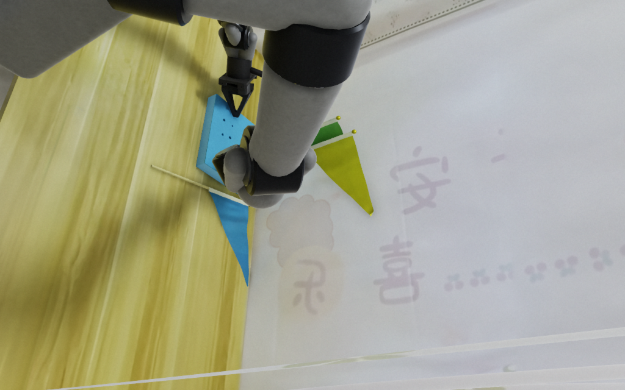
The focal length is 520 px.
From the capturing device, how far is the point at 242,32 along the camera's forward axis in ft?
3.619

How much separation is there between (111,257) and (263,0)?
63.9 cm

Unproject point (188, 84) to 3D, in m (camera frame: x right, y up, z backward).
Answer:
(-0.284, 0.253, -1.184)

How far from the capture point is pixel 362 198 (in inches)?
42.96

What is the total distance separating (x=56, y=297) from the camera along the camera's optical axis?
2.623ft

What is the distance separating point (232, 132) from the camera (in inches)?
48.49

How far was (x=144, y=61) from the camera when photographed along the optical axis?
3.562ft

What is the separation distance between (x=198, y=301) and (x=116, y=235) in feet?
0.727

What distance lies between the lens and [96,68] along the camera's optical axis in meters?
0.976

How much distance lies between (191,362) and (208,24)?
2.674 ft

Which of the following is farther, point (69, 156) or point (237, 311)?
point (237, 311)

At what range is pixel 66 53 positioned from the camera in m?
0.626

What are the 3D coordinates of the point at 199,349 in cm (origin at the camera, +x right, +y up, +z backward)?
(-22.0, -30.3, -101.4)

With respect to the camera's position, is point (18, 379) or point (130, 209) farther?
point (130, 209)

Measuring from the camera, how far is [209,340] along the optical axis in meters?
1.042

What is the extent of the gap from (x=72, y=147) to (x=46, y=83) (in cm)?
11.5

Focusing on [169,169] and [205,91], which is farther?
[205,91]
